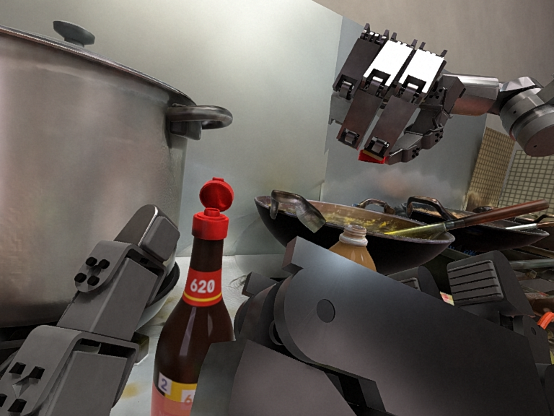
pixel [60, 322] → the ladle at [500, 213] length: 773 mm
the pot lid at [82, 36] distance from pixel [473, 403]: 500 mm
pixel [262, 243] depth value: 917 mm
